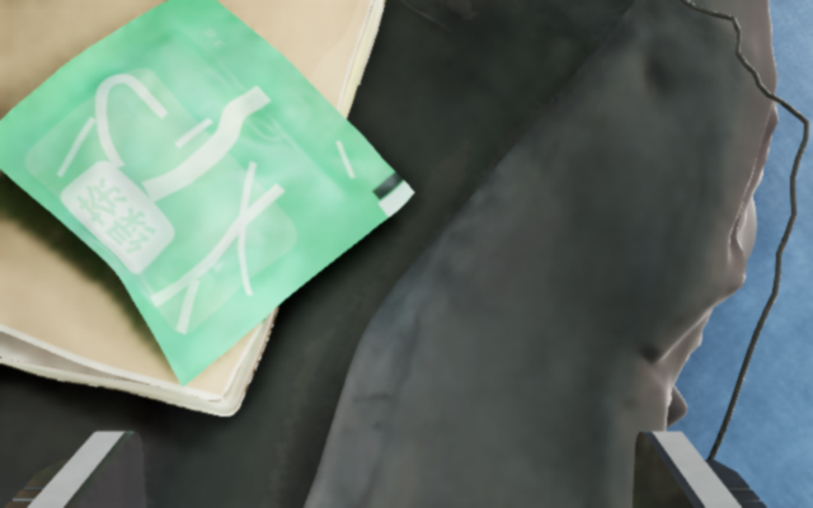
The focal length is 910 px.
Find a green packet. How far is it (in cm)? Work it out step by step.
Position in the image: (255, 205)
Opposite edges: (94, 44), (298, 289)
Span in pixels = sqrt((298 - 94)^2 + (289 - 44)^2) = 319 px
Actual span ≈ 9.6 cm
Depth = focal length * actual span / span in pixels = 910 * 9.6 / 319 = 27.4 cm
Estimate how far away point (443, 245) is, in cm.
24.8
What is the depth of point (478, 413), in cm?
24.1
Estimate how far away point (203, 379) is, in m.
0.252
